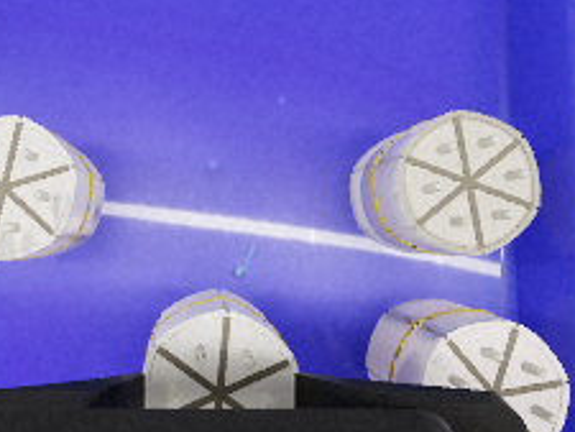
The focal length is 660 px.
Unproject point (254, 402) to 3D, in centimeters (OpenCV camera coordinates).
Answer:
(-0.9, 4.5, 16.3)

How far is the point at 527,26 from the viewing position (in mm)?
246

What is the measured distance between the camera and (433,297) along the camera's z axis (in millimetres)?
246

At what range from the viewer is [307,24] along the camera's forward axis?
0.240 meters

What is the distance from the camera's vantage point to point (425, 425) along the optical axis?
93mm

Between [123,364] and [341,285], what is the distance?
0.265 ft

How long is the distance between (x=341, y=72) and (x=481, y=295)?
9.4cm

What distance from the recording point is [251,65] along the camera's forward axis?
0.236m

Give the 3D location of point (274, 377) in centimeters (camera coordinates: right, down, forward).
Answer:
(-0.4, 3.9, 16.4)

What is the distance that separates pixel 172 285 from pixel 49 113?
75mm

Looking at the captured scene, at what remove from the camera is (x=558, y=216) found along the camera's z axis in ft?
0.773

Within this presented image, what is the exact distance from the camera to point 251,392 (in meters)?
0.163

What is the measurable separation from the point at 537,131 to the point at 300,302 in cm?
10.1

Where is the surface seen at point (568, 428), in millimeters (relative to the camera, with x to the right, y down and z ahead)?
(88, 68, 233)

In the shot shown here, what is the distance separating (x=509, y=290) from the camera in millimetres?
251

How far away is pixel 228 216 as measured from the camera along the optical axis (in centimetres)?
23.3
